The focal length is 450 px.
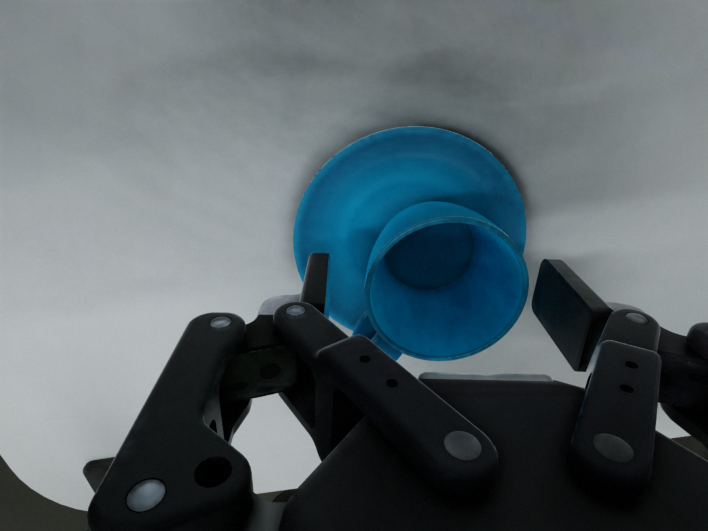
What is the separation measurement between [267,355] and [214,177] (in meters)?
0.104

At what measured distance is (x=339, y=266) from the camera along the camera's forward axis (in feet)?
0.669

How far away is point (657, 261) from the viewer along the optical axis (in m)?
0.207

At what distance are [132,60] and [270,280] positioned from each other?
104 mm

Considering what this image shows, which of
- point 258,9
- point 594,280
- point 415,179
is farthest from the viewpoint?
point 594,280

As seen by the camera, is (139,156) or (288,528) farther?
(139,156)

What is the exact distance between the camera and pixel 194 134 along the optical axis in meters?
0.183

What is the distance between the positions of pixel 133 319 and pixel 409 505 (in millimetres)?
190

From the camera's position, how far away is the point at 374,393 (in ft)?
0.277

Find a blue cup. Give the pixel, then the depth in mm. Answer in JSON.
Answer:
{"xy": [453, 261], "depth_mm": 198}

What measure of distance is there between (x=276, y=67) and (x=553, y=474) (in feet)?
0.521

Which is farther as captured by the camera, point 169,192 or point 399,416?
point 169,192

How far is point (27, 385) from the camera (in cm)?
23.9

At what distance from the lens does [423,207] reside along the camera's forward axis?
166 millimetres

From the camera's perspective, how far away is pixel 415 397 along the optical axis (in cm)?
8.3

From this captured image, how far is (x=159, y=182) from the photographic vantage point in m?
0.191

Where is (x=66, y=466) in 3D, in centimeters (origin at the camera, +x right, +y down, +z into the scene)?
(-16.9, 11.8, 26.6)

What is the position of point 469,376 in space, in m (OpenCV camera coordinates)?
(0.026, 0.025, 0.101)
